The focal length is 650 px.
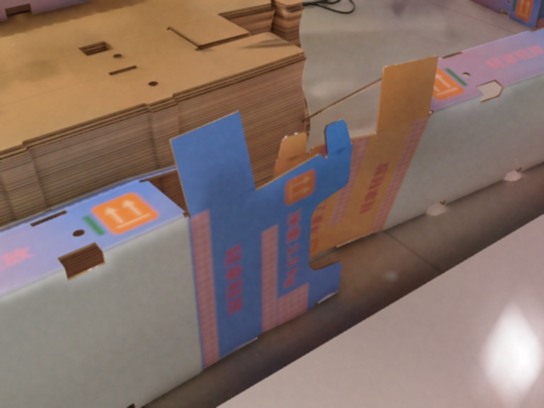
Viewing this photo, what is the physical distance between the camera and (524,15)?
165.3 cm

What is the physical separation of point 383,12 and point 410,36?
177mm

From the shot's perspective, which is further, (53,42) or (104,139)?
(53,42)

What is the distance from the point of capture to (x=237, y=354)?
32.35 inches

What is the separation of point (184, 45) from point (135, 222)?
32.3 cm

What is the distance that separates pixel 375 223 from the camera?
0.979 meters

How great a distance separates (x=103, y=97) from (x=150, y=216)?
7.35 inches

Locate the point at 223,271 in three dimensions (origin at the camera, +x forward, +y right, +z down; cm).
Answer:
(72.5, -5.3, 7.5)

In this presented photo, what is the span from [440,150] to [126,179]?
43.3cm

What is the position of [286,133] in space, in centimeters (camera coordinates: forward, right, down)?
(89.5, 1.9, -9.6)

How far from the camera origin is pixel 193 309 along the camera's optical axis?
72.6 centimetres

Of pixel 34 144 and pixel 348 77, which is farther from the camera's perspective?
pixel 348 77

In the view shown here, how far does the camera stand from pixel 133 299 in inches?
25.96

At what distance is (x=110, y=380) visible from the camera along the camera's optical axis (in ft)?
2.301

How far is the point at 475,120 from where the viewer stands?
0.899 metres

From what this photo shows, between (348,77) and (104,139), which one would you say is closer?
(104,139)

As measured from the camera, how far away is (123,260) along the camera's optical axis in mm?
624

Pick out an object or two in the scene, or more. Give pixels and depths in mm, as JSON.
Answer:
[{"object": "cardboard packaging", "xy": [172, 272], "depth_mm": 675}]
